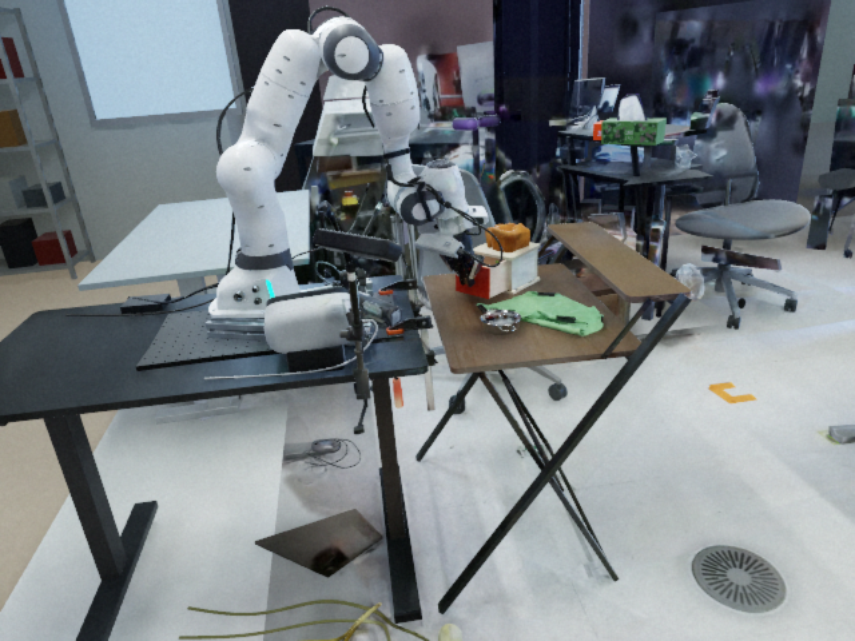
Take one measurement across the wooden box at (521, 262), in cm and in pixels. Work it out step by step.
True size ≈ 12.1 cm
Edges: (521, 248), (521, 289)
Apparent size = 289 - 248 = 41 px
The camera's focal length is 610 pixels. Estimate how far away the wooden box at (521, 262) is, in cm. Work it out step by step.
Depth = focal length · true size / apparent size = 610 · 12.1 / 41 = 180.0 cm
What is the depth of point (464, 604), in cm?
164.9
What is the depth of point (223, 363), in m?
1.368
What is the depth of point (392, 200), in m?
1.542
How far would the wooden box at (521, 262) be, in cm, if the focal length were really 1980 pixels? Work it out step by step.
Depth = focal length · true size / apparent size = 1980 · 12.1 / 41 = 584.3 cm
